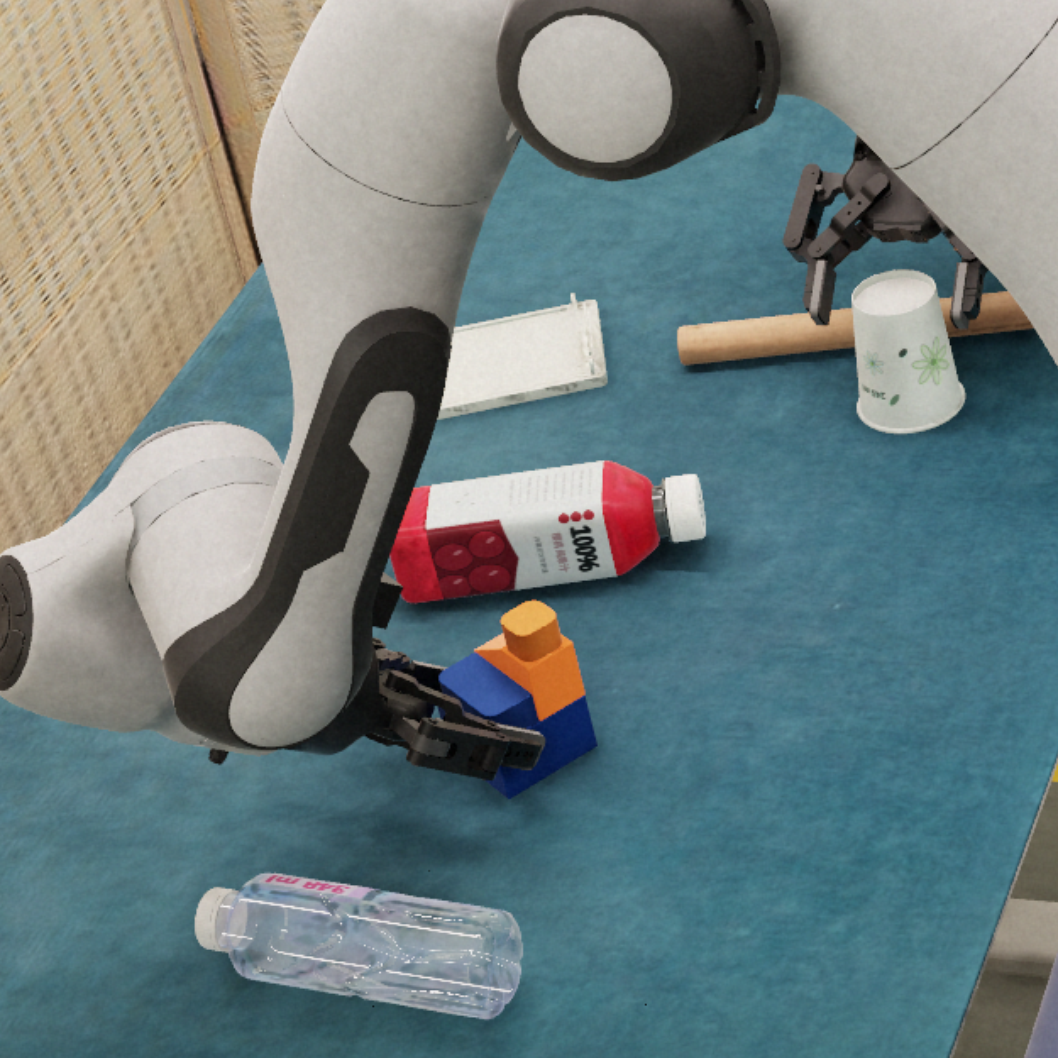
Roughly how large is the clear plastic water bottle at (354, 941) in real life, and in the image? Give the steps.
Physical size ≈ 17.2 cm
Edges: (216, 918), (521, 969)
Apparent size = √((521 − 216)² + (969 − 918)²) = 309 px
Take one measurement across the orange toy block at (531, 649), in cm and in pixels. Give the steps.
Physical size ≈ 6.7 cm
Edges: (501, 618), (578, 699)
Apparent size = √((578 − 501)² + (699 − 618)²) = 112 px
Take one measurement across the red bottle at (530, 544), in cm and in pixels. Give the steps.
Physical size ≈ 7.2 cm
Edges: (520, 472), (537, 587)
Apparent size = √((537 − 520)² + (587 − 472)²) = 116 px
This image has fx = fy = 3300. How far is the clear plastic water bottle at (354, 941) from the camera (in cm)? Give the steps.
Distance = focal length × physical size ÷ apparent size = 3300 × 17.2 ÷ 309 = 183.7 cm
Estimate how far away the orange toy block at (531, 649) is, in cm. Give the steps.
Distance = focal length × physical size ÷ apparent size = 3300 × 6.7 ÷ 112 = 197.4 cm
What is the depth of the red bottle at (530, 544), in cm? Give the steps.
Distance = focal length × physical size ÷ apparent size = 3300 × 7.2 ÷ 116 = 204.8 cm
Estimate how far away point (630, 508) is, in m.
2.013
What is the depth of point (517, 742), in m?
1.839
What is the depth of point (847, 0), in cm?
138.8
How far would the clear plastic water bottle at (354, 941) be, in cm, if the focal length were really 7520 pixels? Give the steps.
Distance = focal length × physical size ÷ apparent size = 7520 × 17.2 ÷ 309 = 418.6 cm
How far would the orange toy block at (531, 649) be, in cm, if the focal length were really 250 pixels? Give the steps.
Distance = focal length × physical size ÷ apparent size = 250 × 6.7 ÷ 112 = 15.0 cm
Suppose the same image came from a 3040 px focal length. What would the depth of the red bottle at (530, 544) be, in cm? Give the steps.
Distance = focal length × physical size ÷ apparent size = 3040 × 7.2 ÷ 116 = 188.7 cm
